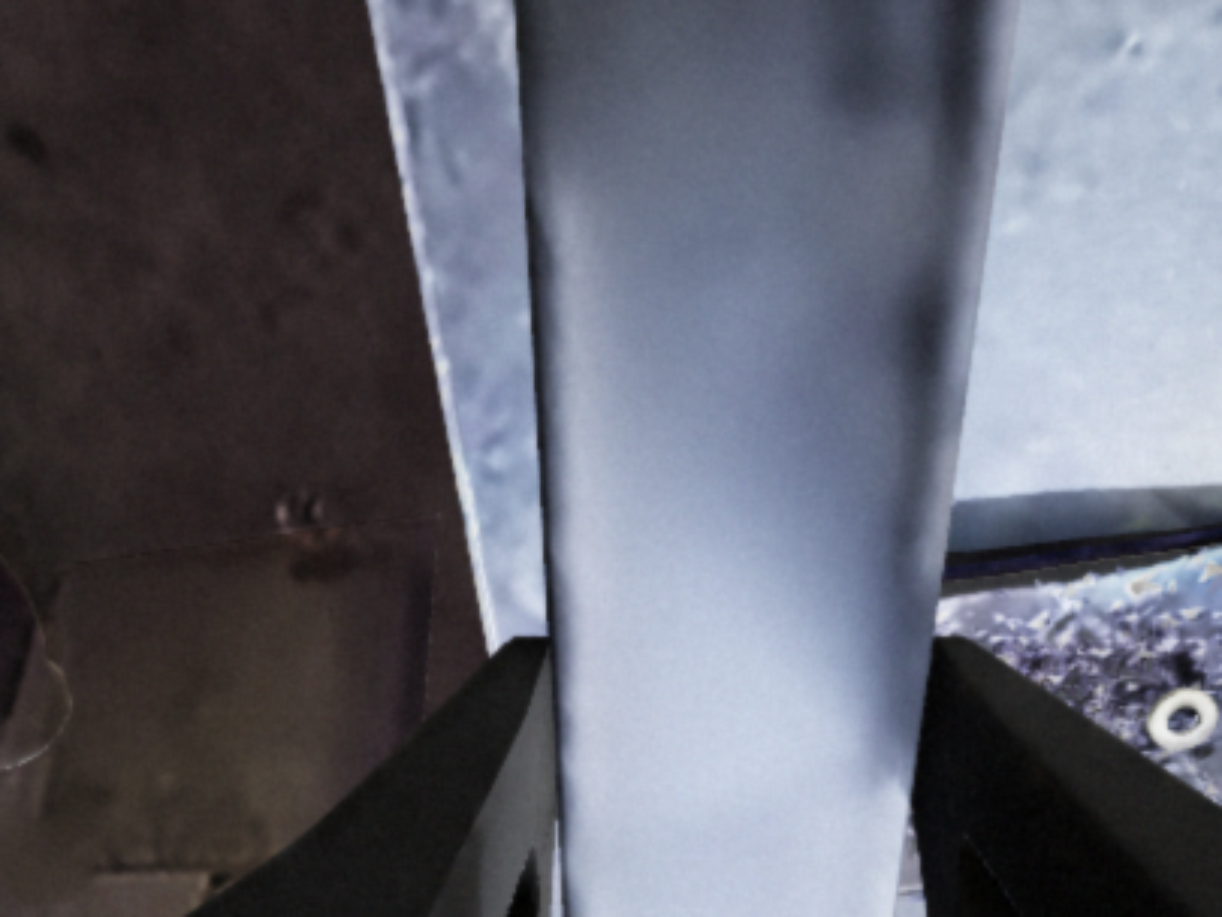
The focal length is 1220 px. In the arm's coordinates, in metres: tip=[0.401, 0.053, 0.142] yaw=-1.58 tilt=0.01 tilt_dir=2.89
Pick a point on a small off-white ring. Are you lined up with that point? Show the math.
Small off-white ring: at (1157, 725)
Going straight down, the gripper lands at: (690, 121)
Offset right in the image ≈ 0.117 m
Offset up in the image ≈ -0.144 m
Image right, in the arm's axes = (cos(yaw), sin(yaw)) = (cos(-1.58), sin(-1.58)) = (-0.009, -1.000)
Image up, in the arm's axes = (-sin(yaw), cos(yaw)) = (1.000, -0.009)
Move = offset right × image right + offset up × image up = 0.117 × (-0.009, -1.000) + (-0.144) × (1.000, -0.009) = (-0.145, -0.116) m
New position = tip + move = (0.401, 0.053) + (-0.145, -0.116) = (0.256, -0.063) m
Distance to move = √((-0.145)² + (-0.116)²) = 0.186 m
Lined up (within 0.02 m)? 0.186 ≥ 0.02, so no
